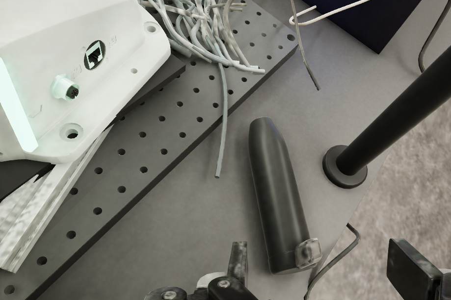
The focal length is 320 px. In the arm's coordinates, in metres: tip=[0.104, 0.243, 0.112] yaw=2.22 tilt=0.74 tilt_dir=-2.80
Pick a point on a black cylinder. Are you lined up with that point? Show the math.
Black cylinder: pixel (295, 237)
Going straight down, the gripper lands at: (252, 287)
Gap right in the image ≈ 0.026 m
Gap up in the image ≈ 0.034 m
Image right, in the arm's axes = (cos(yaw), sin(yaw)) = (cos(2.22), sin(2.22)) = (-0.605, 0.797)
Image up, in the arm's axes = (-sin(yaw), cos(yaw)) = (-0.797, -0.605)
Move = gap right × image right + gap up × image up = 0.026 × (-0.605, 0.797) + 0.034 × (-0.797, -0.605) = (-0.043, 0.000) m
Target = tip + move = (0.104, 0.243) + (-0.043, 0.000) = (0.061, 0.243) m
Length of the move = √((-0.043)² + 0.000²) = 0.043 m
Lined up (within 0.02 m)? 0.043 ≥ 0.02, so no
